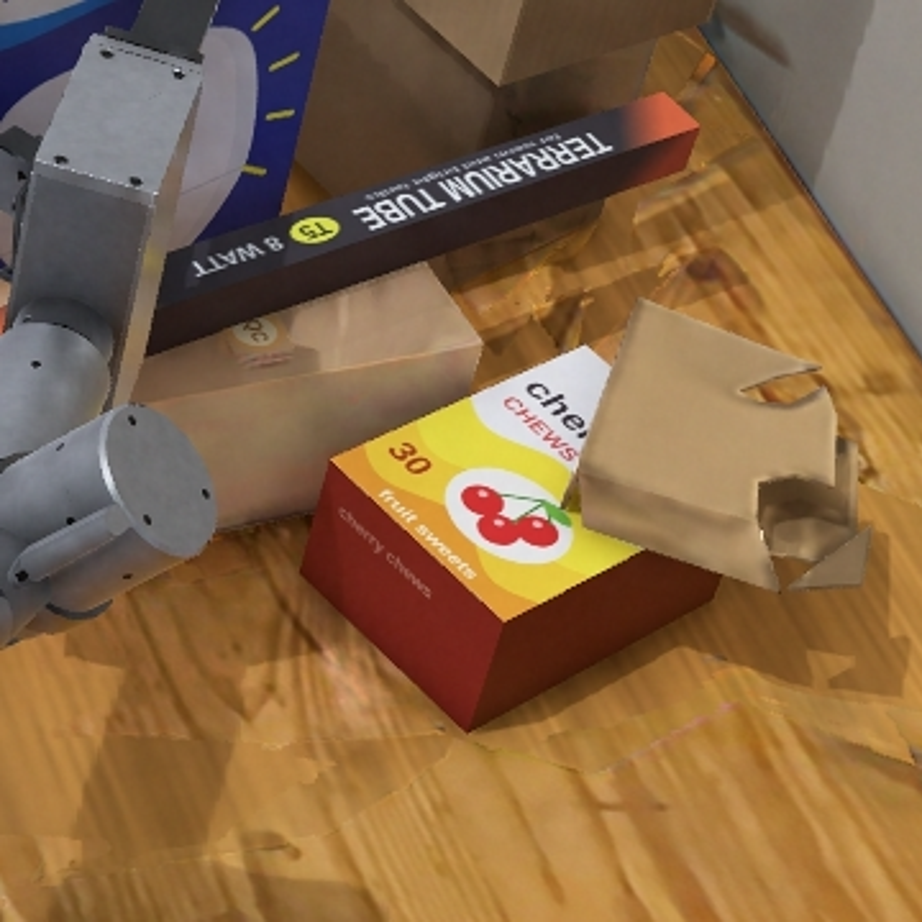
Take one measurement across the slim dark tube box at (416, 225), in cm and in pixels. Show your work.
Actual size ≈ 3.8 cm
Edges: (399, 176), (428, 258)
Size in the image = √((428 − 399)² + (258 − 176)²) = 87 px
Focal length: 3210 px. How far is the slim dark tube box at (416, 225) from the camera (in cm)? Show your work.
Depth = focal length × actual size / size in the image = 3210 × 3.8 / 87 = 140.2 cm
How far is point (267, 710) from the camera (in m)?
1.325
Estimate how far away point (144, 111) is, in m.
1.155
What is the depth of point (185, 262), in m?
1.336
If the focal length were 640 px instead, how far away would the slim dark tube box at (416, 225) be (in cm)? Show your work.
Depth = focal length × actual size / size in the image = 640 × 3.8 / 87 = 28.0 cm
